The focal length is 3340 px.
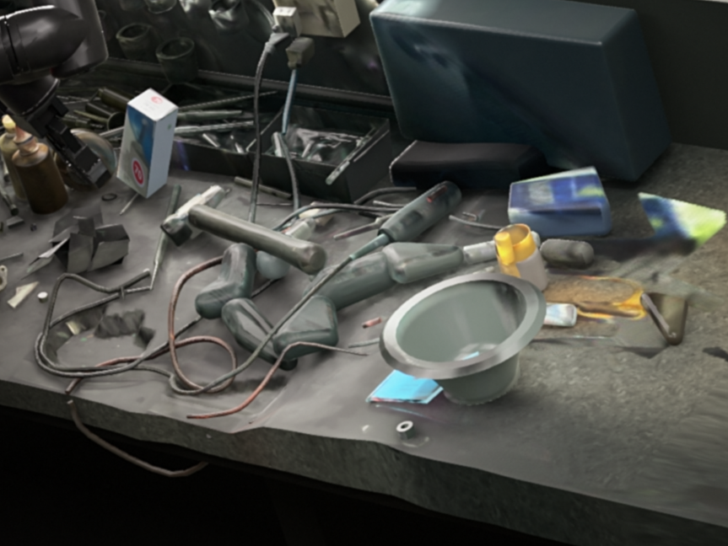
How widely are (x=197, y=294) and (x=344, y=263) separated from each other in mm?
214

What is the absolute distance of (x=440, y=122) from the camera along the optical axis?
4.509m

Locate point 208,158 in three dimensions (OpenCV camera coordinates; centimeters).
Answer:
(-22.0, -16.2, 473.0)

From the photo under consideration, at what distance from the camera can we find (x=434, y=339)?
13.439 feet

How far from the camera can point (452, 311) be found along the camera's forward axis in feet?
13.474

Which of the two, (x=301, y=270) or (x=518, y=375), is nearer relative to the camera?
(x=518, y=375)

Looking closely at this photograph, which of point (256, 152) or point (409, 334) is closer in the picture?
point (409, 334)

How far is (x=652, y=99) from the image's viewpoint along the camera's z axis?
4328 mm

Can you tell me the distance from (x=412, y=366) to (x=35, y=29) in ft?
2.069

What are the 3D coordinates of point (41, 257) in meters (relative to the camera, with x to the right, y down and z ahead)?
(-0.444, -0.021, 4.609)

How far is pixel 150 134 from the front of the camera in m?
4.662

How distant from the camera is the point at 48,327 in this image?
4.499 meters

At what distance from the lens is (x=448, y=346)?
4103mm

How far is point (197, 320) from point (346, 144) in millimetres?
361

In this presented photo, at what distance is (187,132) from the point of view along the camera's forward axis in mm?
4782

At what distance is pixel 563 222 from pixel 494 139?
0.229 metres

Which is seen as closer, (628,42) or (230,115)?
(628,42)
